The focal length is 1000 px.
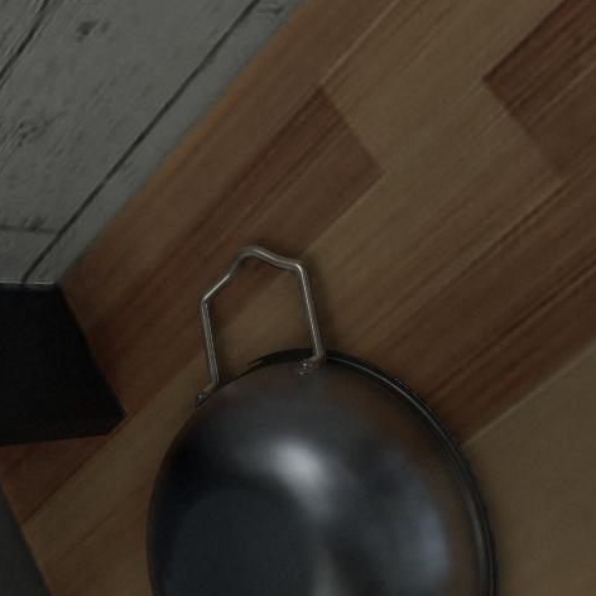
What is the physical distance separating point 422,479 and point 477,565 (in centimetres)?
2.2

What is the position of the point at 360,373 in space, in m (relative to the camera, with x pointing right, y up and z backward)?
(0.014, -0.018, -0.230)

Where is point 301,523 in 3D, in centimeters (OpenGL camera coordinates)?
(0.1, -4.7, -20.6)

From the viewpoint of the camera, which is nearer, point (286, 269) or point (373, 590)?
point (373, 590)

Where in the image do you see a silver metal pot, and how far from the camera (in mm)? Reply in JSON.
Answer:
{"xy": [303, 496], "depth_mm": 207}

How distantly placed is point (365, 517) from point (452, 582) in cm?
2.3

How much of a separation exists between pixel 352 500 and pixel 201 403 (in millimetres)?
55

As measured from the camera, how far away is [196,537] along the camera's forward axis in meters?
0.221

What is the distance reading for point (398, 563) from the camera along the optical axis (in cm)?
20.2

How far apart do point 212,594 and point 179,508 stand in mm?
20

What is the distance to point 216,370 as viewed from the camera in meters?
0.251

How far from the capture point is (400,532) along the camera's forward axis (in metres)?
0.203

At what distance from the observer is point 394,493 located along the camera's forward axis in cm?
20.6

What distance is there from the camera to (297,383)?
0.738 ft

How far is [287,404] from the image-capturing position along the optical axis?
21.9cm

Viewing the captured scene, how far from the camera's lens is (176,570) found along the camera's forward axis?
0.224 meters
